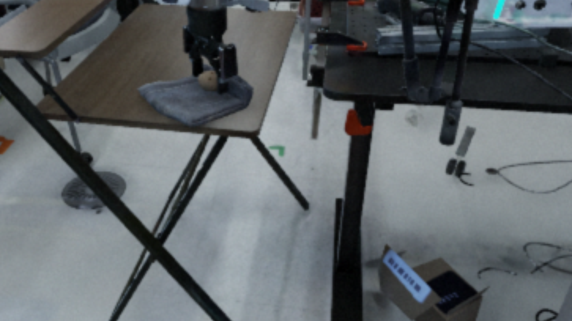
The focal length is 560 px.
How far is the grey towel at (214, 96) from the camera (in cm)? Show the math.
Actual span ≈ 19.4 cm
Opposite edges: (153, 108), (253, 90)
Span in pixels = sqrt((253 - 153)^2 + (108 - 90)^2) = 102 px
Distance = focal length * actual span / span in pixels = 560 * 19.4 / 102 = 106.5 cm
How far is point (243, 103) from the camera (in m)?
1.072
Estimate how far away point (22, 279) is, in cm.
167.2
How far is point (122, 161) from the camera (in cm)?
219.0
